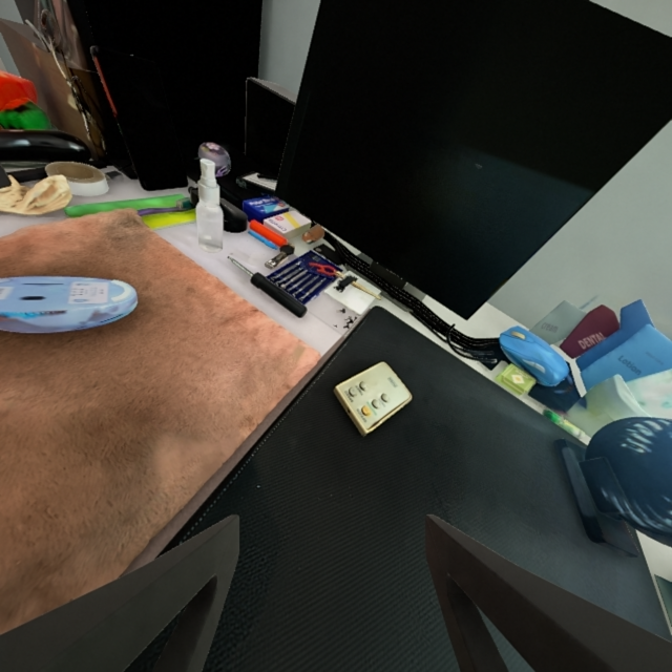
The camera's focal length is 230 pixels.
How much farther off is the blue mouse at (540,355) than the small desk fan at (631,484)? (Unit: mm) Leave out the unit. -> 118
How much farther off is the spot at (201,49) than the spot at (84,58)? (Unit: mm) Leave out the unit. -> 114
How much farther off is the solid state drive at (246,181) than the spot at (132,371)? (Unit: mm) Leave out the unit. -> 208
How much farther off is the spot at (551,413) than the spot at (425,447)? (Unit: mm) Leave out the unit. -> 91
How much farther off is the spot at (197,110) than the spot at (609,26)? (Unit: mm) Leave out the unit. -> 283
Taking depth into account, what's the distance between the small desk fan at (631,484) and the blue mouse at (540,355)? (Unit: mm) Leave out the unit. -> 169
